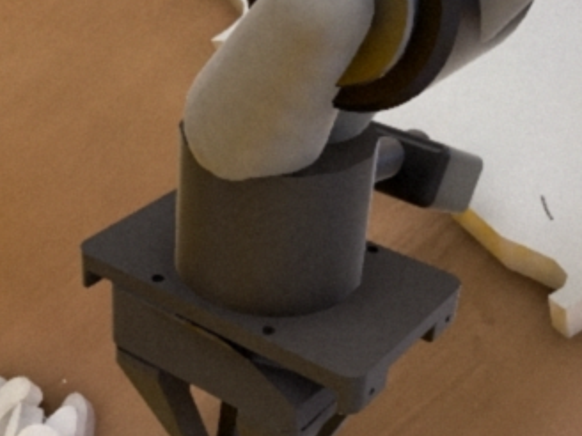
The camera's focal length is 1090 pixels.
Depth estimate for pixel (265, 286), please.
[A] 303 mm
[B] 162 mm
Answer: A
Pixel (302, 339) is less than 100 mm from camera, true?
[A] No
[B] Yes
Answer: A
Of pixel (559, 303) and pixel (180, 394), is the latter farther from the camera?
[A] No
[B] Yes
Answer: A
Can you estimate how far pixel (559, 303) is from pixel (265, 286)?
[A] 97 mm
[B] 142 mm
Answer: B
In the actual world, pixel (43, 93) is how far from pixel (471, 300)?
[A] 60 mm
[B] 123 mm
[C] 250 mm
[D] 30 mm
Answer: C
